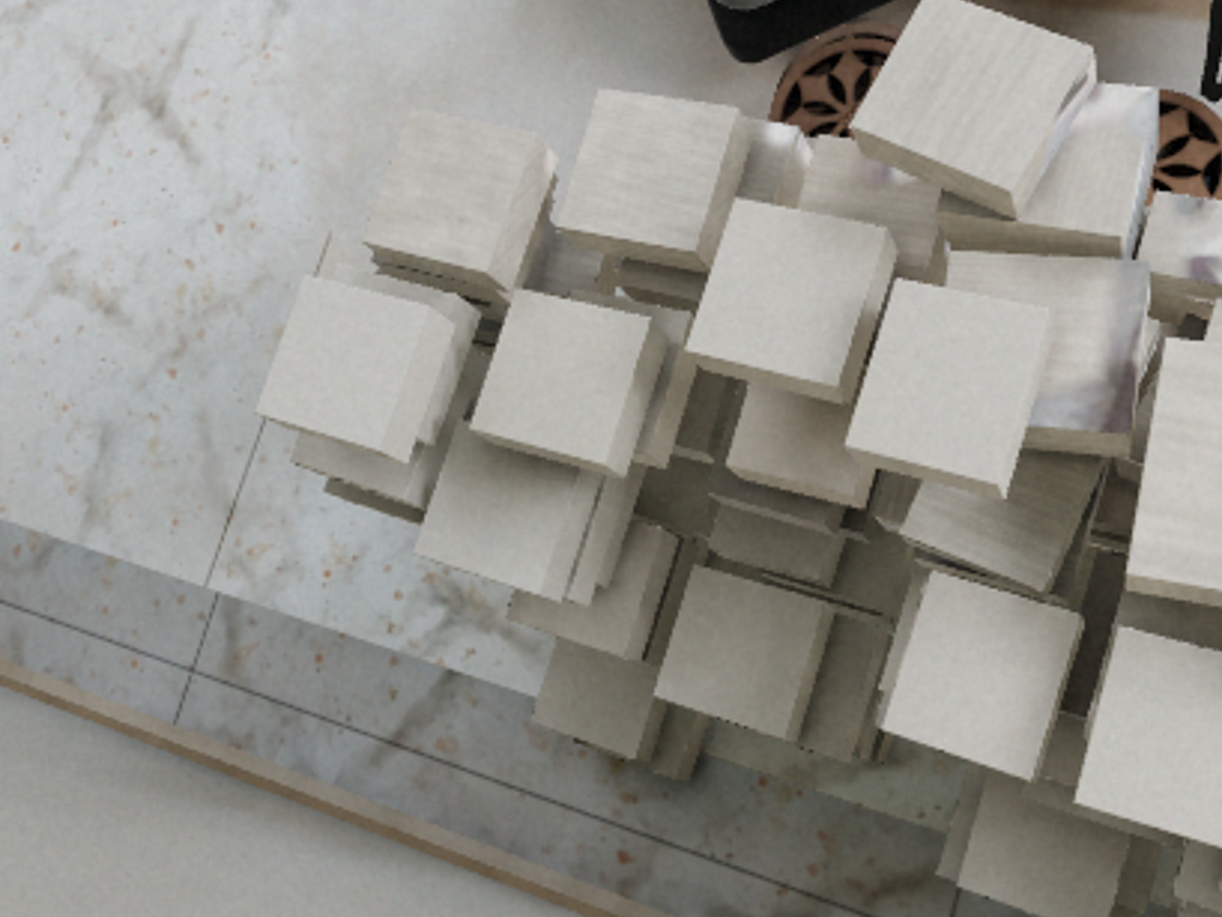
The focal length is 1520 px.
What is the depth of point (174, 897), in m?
0.885
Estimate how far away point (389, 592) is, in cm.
148.3
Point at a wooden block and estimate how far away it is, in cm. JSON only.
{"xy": [936, 416], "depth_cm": 82.4}
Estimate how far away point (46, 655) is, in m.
1.617
